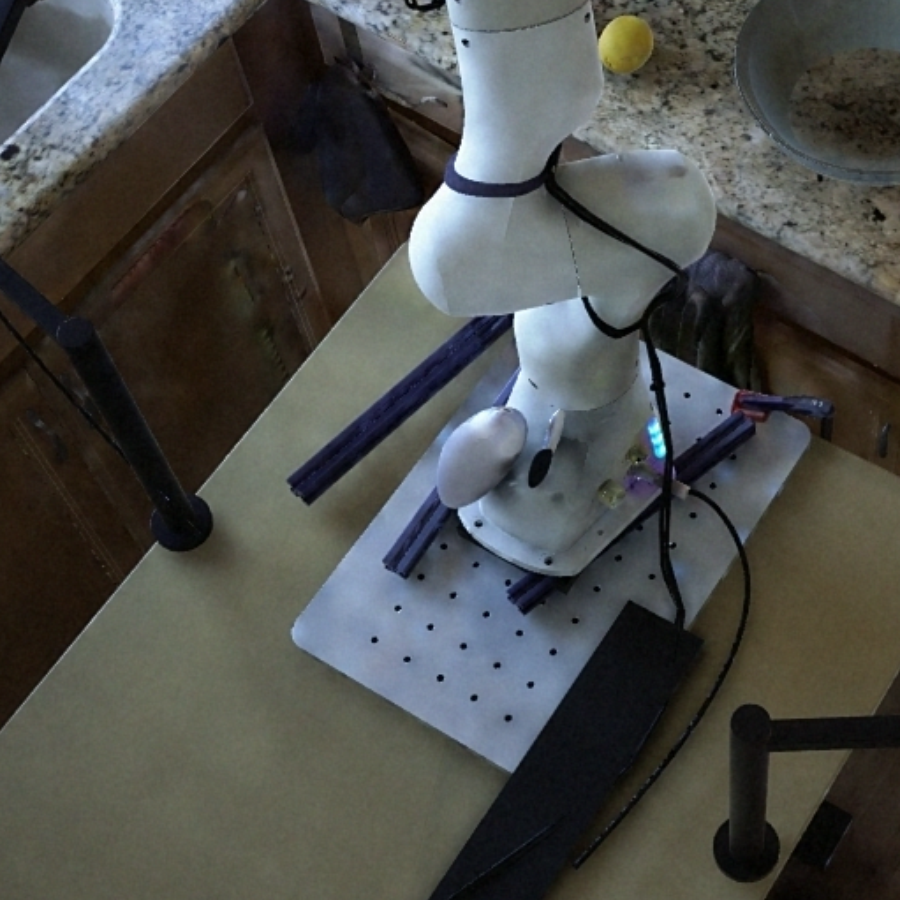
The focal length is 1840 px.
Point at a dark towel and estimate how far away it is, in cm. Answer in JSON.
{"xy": [363, 154], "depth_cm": 230.9}
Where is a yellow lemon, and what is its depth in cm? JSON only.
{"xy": [619, 37], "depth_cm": 196.9}
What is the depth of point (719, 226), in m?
2.007
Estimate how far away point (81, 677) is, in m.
1.744
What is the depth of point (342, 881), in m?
1.640
